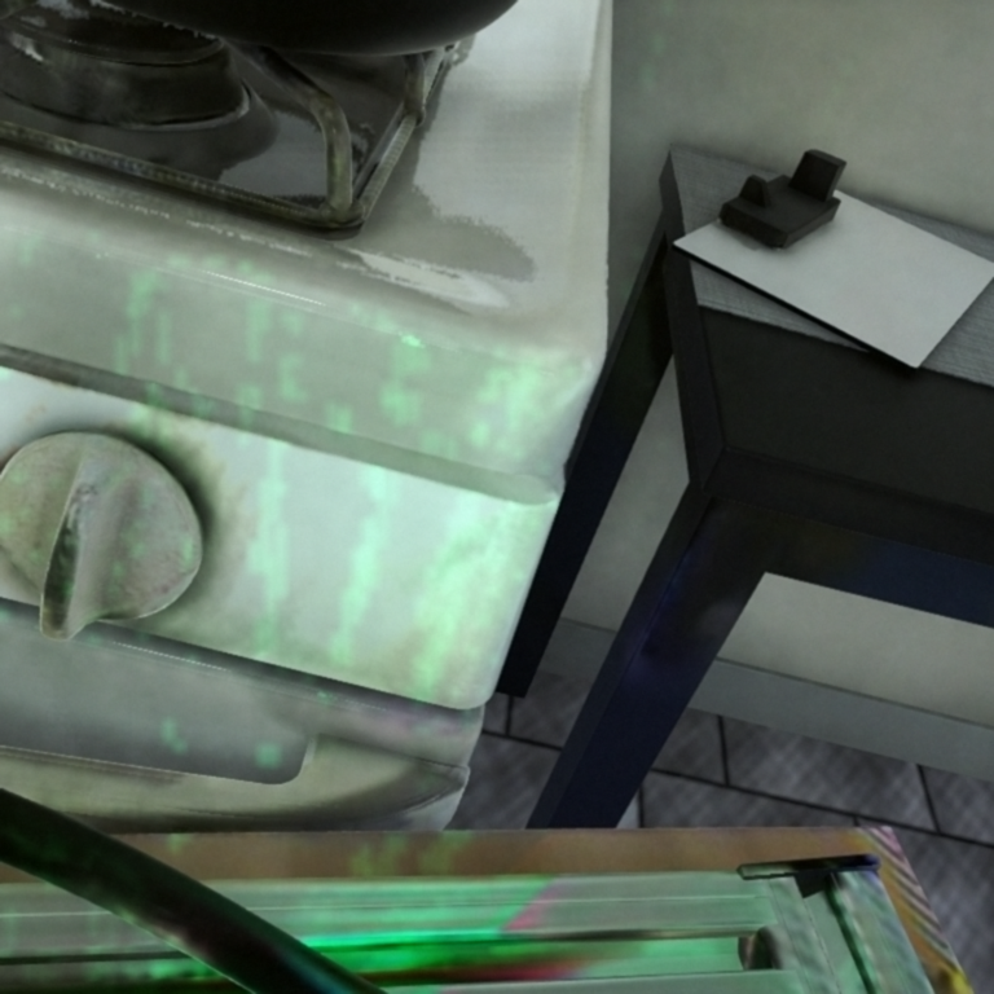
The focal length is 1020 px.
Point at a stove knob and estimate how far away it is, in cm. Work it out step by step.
Position in the image: (144, 542)
Edges: (55, 432), (141, 617)
Apparent size = √((141 − 55)² + (617 − 432)²) = 204 px
Real size ≈ 5.6 cm
Distance from the camera = focal length × real size / apparent size = 1020 × 5.6 / 204 = 28.0 cm
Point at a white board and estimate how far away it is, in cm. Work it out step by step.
Position in the image: (871, 263)
Edges: (738, 195), (965, 312)
Apparent size = √((965 − 738)² + (312 − 195)²) = 255 px
Real size ≈ 20.3 cm
Distance from the camera = focal length × real size / apparent size = 1020 × 20.3 / 255 = 81.2 cm
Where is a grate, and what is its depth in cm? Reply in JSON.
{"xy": [277, 66], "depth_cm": 29.3}
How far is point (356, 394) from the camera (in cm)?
25.8
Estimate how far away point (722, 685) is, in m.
1.416
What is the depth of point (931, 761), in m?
1.472
